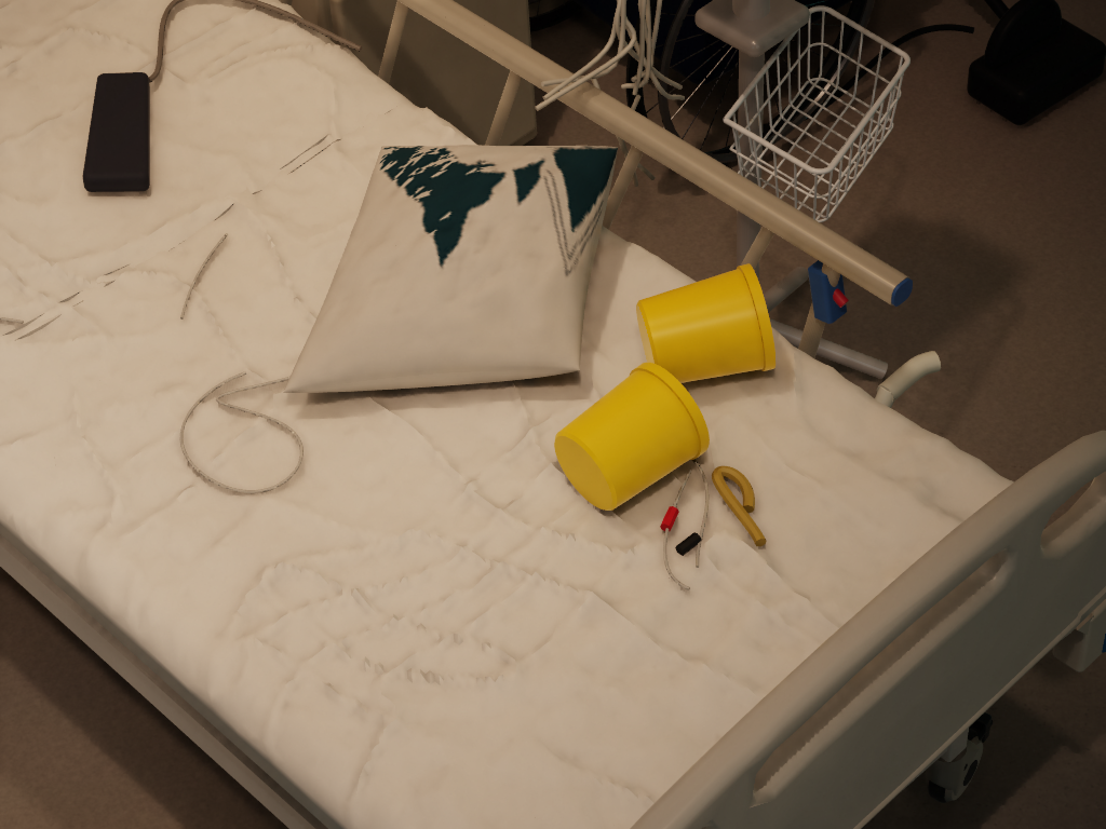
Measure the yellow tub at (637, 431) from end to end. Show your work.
True size: about 17.6 cm
Edge pixels: (570, 481), (691, 395)
Size in the image = sqrt((691 - 570)^2 + (481 - 395)^2) = 148 px
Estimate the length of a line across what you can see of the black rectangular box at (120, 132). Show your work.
True size: about 8.2 cm
Edge pixels: (88, 132), (150, 132)
Size in the image = 150 - 88 = 62 px
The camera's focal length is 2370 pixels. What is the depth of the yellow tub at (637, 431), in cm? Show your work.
Distance from the camera = focal length * true size / size in the image = 2370 * 17.6 / 148 = 281.8 cm
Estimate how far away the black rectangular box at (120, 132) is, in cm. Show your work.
Distance from the camera = focal length * true size / size in the image = 2370 * 8.2 / 62 = 313.5 cm
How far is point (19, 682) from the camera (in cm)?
344.4
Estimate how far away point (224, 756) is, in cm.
275.9
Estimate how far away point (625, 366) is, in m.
2.937
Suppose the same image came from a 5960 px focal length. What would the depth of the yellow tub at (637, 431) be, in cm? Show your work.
Distance from the camera = focal length * true size / size in the image = 5960 * 17.6 / 148 = 708.8 cm
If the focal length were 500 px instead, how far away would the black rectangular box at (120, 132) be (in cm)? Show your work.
Distance from the camera = focal length * true size / size in the image = 500 * 8.2 / 62 = 66.1 cm
